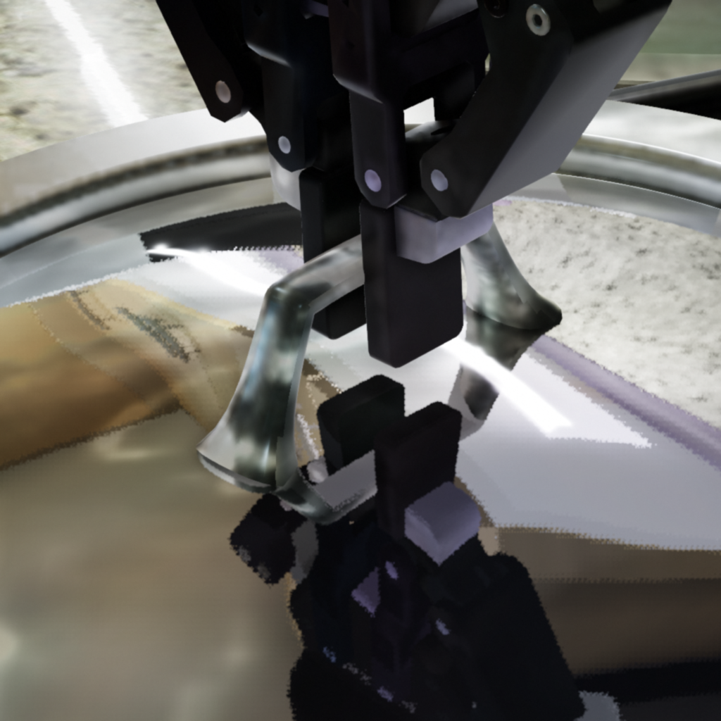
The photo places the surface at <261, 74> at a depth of 52.1 centimetres.
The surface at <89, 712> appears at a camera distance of 47.0 centimetres.
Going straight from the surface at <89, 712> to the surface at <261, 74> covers 13.5 centimetres.
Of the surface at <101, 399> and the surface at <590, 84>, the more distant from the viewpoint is the surface at <101, 399>.
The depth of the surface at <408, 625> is 47.9 centimetres.
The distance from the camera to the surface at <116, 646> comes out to 48.1 centimetres.
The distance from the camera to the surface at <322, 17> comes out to 50.2 centimetres.
